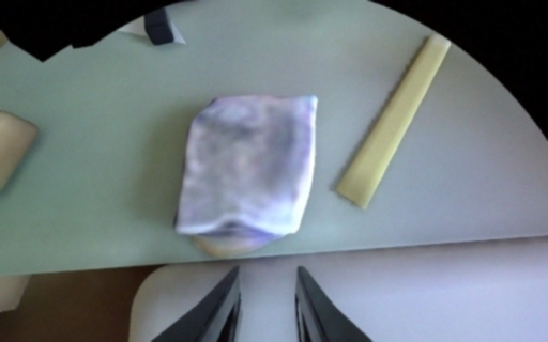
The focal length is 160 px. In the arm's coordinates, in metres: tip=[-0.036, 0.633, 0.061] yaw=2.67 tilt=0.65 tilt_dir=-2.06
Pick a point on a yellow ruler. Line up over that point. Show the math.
Yellow ruler: at (367, 167)
Spot straight below the gripper: (268, 271)
Error right in the picture ≈ 0.085 m
Error up in the picture ≈ 0.078 m
Picture right, in the arm's axes = (cos(yaw), sin(yaw)) = (cos(2.67), sin(2.67)) = (-0.891, 0.454)
Picture up, in the arm's axes = (-sin(yaw), cos(yaw)) = (-0.454, -0.891)
Move = error right × picture right + error up × picture up = 0.085 × (-0.891, 0.454) + 0.078 × (-0.454, -0.891) = (-0.111, -0.031) m
Goal = tip + move = (-0.036, 0.633) + (-0.111, -0.031) = (-0.147, 0.602) m
Distance to move = √((-0.111)² + (-0.031)²) = 0.115 m
Lined up before the move (within 0.02 m)? 0.115 ≥ 0.02, so no
